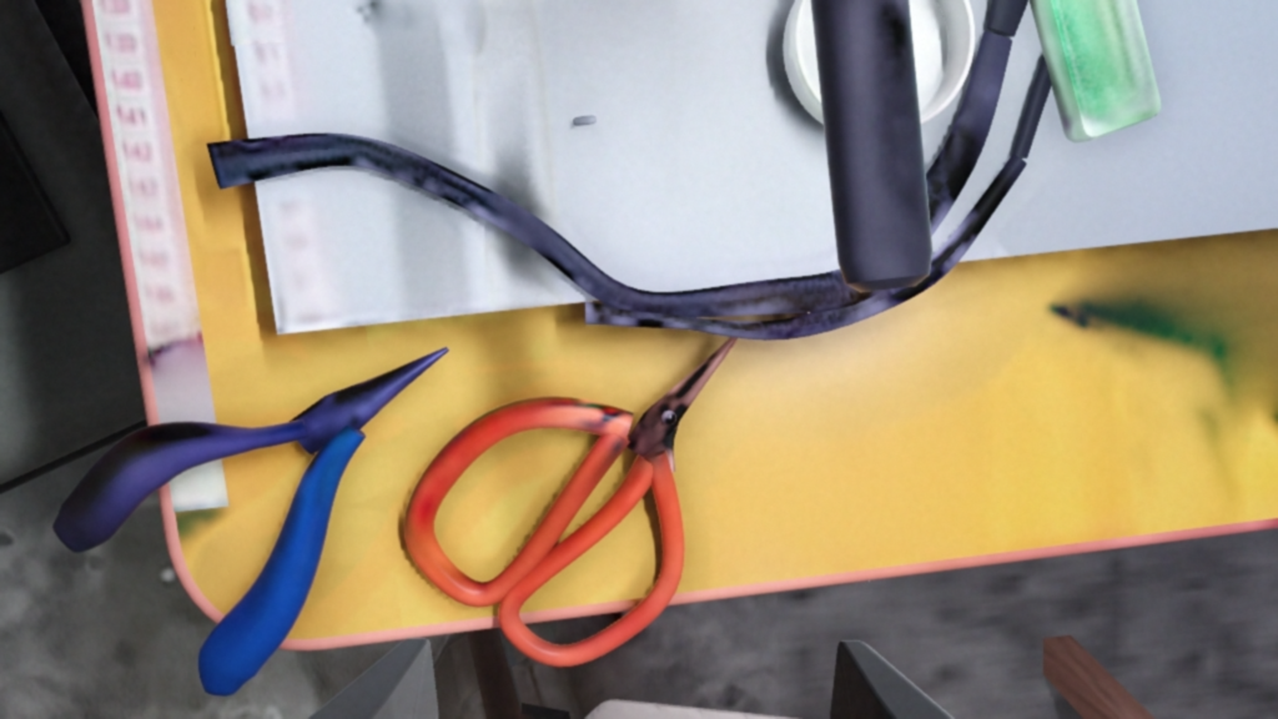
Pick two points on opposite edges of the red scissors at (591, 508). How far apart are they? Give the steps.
Real size ~ 8.1 cm
Edges: (558, 395), (629, 638)
Size in pixels = sqrt((629 - 558)**2 + (638 - 395)**2) = 253 px
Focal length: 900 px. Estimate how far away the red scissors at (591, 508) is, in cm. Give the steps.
Depth = focal length * real size / size in pixels = 900 * 8.1 / 253 = 28.8 cm
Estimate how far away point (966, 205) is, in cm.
27.1
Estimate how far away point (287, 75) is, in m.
0.243
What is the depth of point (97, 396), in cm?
68.1
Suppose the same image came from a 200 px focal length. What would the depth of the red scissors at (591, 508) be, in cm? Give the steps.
Depth = focal length * real size / size in pixels = 200 * 8.1 / 253 = 6.4 cm
